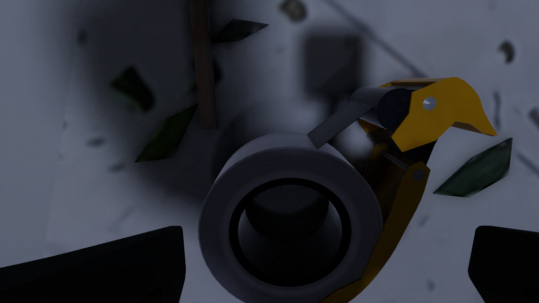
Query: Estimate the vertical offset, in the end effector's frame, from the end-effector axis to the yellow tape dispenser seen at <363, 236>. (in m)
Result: 0.047 down
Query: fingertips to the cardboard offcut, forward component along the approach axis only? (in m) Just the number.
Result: 0.133
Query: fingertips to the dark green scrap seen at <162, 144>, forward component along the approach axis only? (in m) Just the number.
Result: 0.134
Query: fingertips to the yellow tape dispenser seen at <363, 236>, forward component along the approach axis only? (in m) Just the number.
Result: 0.085
